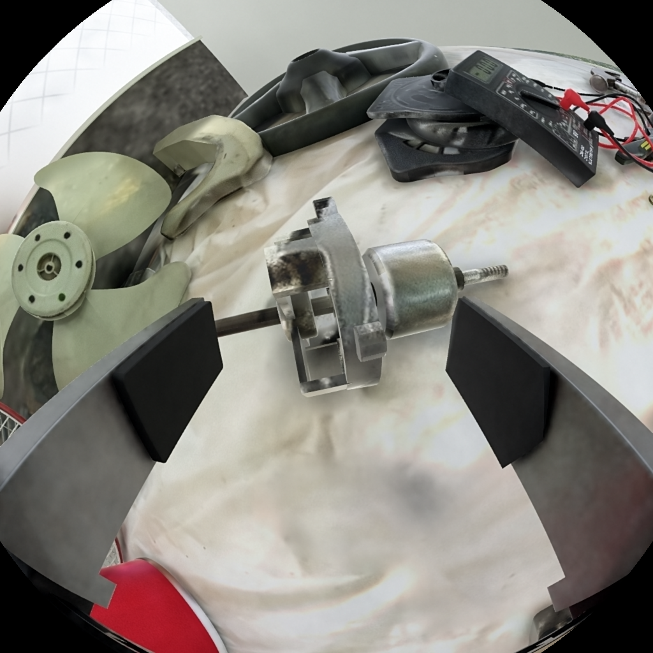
distance the spot at pixel 207,178 to the spot at pixel 121,454 (cm): 33.4
far object the black multimeter at 470,78 vs the black spoked wheel at 330,84: black spoked wheel
more distant: the metal motor rotor at 359,298 or the spot at pixel 359,77: spot at pixel 359,77
the curved cream component at 230,140 z-depth (cm): 27.2
measured distance the spot at pixel 344,266 to the metal motor rotor at 359,298 (cm): 1.1
estimated 3D distance, the black spoked wheel at 330,84 to the black multimeter at 470,78 (cm): 22.9
camera-to-spot at pixel 471,134 distance (cm): 13.7
the spot at pixel 121,454 compared to the spot at pixel 354,352, nearer: spot at pixel 121,454
